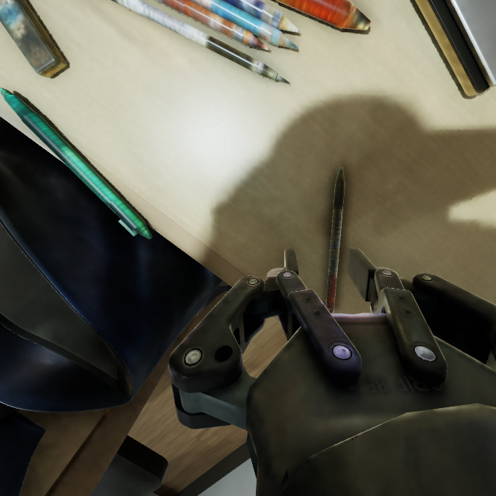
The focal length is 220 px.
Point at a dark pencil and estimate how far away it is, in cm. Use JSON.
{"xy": [339, 181], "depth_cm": 17.0}
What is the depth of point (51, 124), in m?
0.17
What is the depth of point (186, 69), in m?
0.16
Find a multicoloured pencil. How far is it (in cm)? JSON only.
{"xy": [183, 7], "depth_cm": 14.1}
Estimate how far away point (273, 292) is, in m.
0.12
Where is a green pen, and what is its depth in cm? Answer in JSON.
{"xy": [51, 142], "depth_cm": 16.5}
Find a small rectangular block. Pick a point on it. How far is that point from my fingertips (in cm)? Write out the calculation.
Where the fingertips would meet: at (321, 258), depth ≈ 16.9 cm
Small rectangular block: at (27, 21), depth ≈ 14.4 cm
Ahead = object depth - fingertip depth = 14.4 - 16.9 = -2.5 cm
Right of the fingertips ≈ -19.6 cm
Down from the fingertips ≈ -15.8 cm
Total distance = √(ahead² + right² + down²) = √((-2.5)² + (-19.6)² + (-15.8)²) = 25.3 cm
